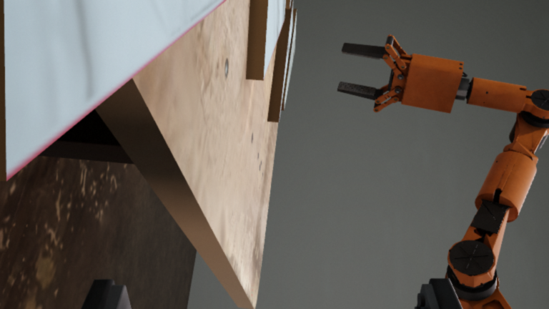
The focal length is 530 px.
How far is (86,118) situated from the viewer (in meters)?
0.76

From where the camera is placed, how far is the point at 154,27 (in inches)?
6.37

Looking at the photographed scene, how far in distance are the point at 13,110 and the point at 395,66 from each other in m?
0.80

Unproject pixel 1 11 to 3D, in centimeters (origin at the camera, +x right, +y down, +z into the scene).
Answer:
(-4.4, -2.3, 8.5)

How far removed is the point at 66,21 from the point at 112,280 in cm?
5.9

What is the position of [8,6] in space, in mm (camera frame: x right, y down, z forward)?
(-44, -24, 87)

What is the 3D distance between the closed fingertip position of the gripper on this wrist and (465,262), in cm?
61.3

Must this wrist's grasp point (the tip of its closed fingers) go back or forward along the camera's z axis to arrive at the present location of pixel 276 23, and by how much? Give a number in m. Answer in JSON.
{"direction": "forward", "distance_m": 0.427}

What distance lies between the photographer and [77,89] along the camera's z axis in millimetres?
114

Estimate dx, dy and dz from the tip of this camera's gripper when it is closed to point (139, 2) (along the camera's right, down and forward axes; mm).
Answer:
(-37, -74, 8)

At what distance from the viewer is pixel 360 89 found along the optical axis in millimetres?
913

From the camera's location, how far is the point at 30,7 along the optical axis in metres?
0.09

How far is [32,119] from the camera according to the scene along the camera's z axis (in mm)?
97

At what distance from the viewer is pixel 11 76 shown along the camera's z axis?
3.50 inches

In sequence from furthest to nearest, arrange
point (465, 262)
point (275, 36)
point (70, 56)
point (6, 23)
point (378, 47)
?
1. point (378, 47)
2. point (465, 262)
3. point (275, 36)
4. point (70, 56)
5. point (6, 23)

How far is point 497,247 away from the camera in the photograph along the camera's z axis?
0.70m

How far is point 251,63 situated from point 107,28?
14.20 inches

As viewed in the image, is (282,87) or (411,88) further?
(411,88)

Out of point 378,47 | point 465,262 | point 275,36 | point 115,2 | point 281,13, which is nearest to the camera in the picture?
point 115,2

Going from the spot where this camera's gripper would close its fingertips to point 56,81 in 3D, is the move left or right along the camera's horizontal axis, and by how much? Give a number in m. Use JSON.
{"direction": "left", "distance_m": 0.042}

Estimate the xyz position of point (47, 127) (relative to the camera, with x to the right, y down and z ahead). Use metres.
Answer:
(-0.044, -0.005, 0.102)

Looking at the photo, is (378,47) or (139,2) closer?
(139,2)

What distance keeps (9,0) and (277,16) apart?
49.7 cm

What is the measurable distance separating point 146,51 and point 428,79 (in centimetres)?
74.3

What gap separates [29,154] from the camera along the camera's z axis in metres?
0.10

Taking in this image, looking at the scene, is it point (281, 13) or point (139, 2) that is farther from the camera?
point (281, 13)
